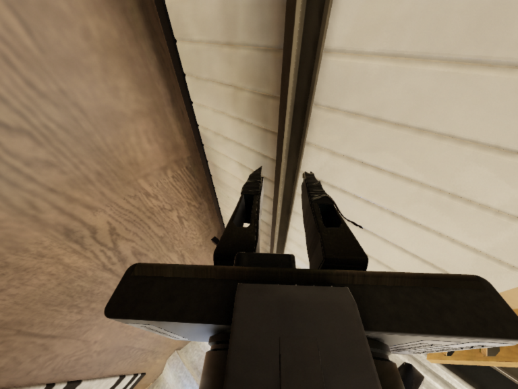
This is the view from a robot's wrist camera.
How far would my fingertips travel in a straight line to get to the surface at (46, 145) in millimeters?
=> Estimated at 310 millimetres.
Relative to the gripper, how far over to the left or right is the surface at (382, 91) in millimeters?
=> Probably 48 millimetres right.
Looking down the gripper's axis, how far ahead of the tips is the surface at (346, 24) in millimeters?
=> Still 23 millimetres.
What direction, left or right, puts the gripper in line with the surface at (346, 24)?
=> Confirmed: right.
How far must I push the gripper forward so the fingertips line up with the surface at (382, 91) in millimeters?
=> 6 millimetres forward.
